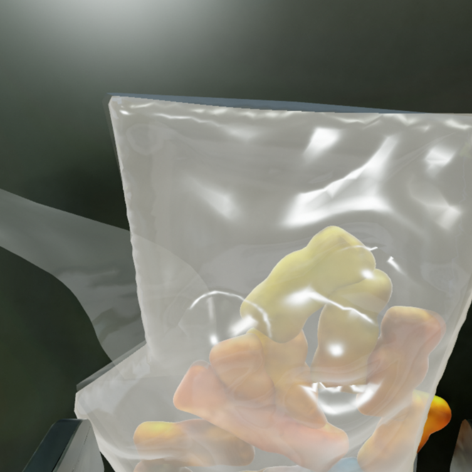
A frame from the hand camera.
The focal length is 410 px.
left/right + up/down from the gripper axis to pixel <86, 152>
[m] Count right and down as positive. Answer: (-0.039, -0.066)
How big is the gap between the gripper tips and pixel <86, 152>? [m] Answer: 0.077
